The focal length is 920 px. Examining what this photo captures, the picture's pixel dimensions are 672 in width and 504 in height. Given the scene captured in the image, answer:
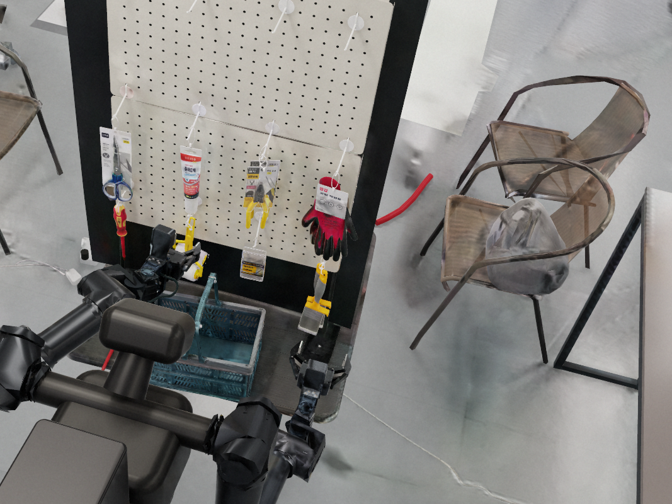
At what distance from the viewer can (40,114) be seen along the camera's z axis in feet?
12.11

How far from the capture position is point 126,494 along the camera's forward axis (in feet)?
4.91

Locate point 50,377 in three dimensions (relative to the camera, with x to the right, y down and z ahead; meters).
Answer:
(-0.509, 0.223, 1.638)

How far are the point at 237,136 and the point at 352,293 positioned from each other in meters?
0.59

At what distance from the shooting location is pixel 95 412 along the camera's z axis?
1.61 meters

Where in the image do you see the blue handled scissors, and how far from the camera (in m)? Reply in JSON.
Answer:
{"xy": [117, 177], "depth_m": 2.180}

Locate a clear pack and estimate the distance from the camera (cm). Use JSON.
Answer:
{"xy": [249, 256], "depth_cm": 229.5}

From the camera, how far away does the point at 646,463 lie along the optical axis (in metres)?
2.19

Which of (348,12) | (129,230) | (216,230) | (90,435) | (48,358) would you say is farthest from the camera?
(129,230)

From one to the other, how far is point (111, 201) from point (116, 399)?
3.109 feet

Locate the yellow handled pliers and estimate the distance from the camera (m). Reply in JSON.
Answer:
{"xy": [262, 185], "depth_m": 2.094}

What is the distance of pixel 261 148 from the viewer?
2146 mm

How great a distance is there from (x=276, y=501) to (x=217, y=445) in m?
0.42

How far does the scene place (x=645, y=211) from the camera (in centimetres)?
283.9

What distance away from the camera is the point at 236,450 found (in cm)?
155.4

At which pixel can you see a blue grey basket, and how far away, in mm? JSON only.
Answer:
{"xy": [204, 372], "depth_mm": 2326}

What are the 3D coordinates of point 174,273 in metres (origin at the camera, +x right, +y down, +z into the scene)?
(-0.385, 0.052, 2.184)

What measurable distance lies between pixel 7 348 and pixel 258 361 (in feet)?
3.10

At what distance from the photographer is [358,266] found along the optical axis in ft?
7.92

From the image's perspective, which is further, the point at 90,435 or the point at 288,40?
the point at 288,40

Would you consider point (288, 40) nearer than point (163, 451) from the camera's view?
No
